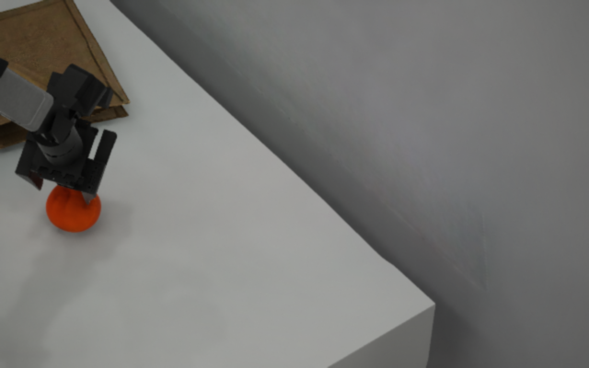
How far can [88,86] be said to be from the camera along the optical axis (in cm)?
247.2

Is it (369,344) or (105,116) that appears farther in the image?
(105,116)

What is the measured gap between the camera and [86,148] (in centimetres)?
256.0

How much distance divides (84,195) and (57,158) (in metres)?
0.09

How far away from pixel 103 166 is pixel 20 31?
0.46 m

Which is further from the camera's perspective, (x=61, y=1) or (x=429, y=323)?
(x=61, y=1)

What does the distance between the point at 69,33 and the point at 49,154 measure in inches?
19.07

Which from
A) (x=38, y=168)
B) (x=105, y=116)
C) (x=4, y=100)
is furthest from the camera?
(x=105, y=116)

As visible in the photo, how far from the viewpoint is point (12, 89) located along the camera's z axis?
2.28 m

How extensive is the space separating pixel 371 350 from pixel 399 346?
7.3 cm

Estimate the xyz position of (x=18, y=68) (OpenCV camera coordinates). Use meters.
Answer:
(-0.448, -0.188, 2.873)

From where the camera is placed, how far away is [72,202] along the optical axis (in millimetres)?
2650

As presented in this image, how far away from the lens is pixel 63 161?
252.9 centimetres

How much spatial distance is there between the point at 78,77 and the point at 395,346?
631 millimetres

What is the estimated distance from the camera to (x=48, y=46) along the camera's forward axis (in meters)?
2.91

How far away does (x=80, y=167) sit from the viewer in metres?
2.55

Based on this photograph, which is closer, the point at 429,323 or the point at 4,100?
the point at 4,100

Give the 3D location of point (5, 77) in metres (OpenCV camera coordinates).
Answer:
(-0.367, -0.135, 2.251)

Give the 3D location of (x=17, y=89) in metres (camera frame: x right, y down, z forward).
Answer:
(-0.359, -0.122, 2.294)

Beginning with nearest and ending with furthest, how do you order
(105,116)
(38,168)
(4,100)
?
(4,100)
(38,168)
(105,116)

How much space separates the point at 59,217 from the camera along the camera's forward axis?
8.722 feet

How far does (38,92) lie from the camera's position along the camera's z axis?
7.674 ft

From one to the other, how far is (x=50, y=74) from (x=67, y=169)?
361 mm
